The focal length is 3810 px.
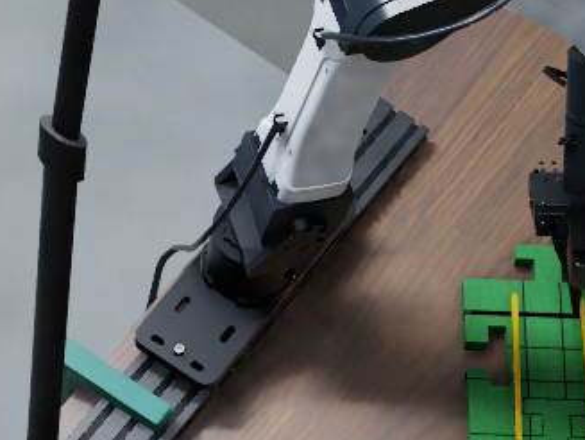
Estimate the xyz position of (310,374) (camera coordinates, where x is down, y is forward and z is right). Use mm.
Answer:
(114, 2818, 13)

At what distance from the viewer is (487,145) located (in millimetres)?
2934

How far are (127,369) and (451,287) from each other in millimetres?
261

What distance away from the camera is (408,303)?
2.86 meters

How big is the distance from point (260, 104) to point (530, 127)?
88.8 cm

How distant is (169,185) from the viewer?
3749 millimetres

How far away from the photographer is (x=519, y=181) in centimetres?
292.1

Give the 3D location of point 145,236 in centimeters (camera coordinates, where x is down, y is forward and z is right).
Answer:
(1.7, 371.7, -14.3)

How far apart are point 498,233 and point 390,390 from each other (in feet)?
0.53

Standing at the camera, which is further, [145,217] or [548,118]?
[145,217]

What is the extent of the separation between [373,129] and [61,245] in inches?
22.38

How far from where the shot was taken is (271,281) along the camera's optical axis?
9.072ft

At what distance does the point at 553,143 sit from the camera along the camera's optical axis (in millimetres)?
2941

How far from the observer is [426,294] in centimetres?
286.2

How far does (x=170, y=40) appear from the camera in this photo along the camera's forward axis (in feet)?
12.58
